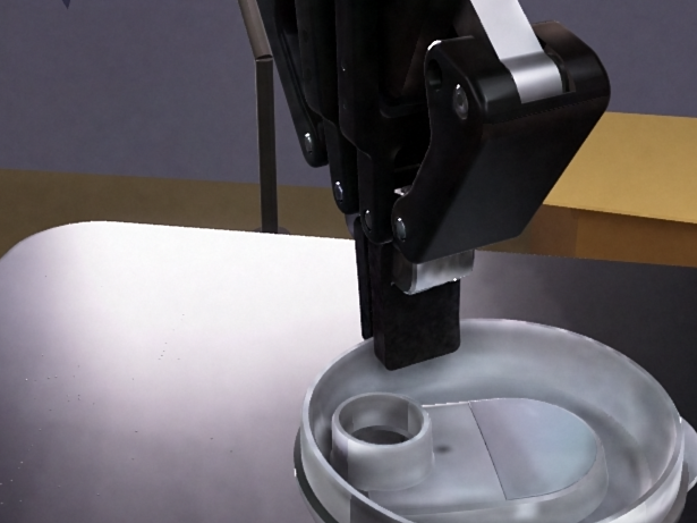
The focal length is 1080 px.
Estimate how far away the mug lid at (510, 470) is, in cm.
23.3
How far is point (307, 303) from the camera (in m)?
0.654
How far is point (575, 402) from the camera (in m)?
0.278
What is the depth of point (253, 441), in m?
0.532
